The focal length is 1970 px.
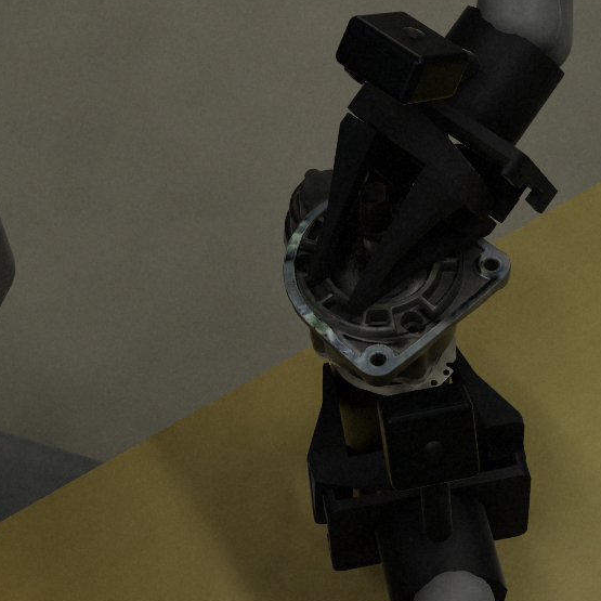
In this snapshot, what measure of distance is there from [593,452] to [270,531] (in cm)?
18.6

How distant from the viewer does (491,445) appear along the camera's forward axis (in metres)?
0.990

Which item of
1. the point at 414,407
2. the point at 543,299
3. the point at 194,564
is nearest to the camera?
the point at 414,407

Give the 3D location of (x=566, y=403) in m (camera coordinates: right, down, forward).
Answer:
(0.151, 0.058, 1.113)

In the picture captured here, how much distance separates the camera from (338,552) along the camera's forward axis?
992 millimetres

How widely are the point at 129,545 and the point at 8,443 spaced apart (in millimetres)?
661

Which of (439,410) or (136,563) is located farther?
(136,563)

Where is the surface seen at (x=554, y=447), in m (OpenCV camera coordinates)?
(0.142, 0.082, 1.098)

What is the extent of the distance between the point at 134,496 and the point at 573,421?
9.83 inches

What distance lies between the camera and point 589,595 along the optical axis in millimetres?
1051

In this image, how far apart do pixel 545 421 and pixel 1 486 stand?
2.348ft

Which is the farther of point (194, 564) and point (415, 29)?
point (194, 564)

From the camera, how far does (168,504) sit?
1095mm

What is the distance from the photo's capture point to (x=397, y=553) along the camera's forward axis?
0.956 m

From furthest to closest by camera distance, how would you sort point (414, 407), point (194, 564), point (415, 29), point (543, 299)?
point (543, 299), point (194, 564), point (414, 407), point (415, 29)

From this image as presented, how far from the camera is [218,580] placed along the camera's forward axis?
3.505 ft

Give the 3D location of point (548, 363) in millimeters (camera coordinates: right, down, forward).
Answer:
(142, 36, 1127)

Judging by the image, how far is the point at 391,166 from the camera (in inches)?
36.73

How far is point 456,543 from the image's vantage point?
948mm

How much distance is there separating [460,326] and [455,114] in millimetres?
272

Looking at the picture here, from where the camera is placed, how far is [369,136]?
903 millimetres

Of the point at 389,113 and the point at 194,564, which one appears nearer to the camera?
the point at 389,113

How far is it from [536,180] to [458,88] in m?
0.055
